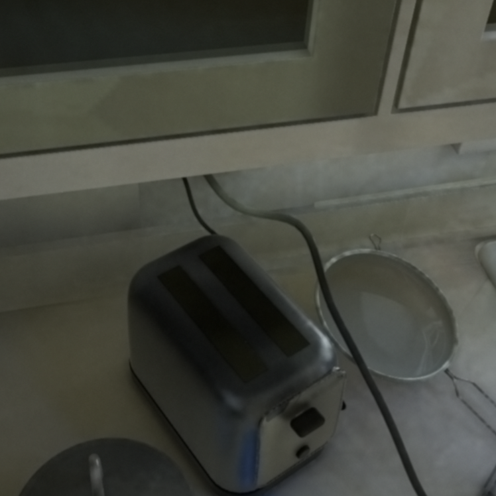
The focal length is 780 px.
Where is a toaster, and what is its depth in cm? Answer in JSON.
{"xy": [265, 354], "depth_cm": 78.4}
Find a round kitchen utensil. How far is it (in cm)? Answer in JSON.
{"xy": [426, 336], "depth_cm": 103.6}
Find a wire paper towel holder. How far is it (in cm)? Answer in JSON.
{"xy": [487, 485], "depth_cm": 88.3}
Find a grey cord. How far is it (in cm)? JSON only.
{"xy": [399, 442], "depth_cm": 81.3}
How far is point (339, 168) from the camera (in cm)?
104.5
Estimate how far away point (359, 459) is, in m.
0.91
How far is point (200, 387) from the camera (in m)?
0.78
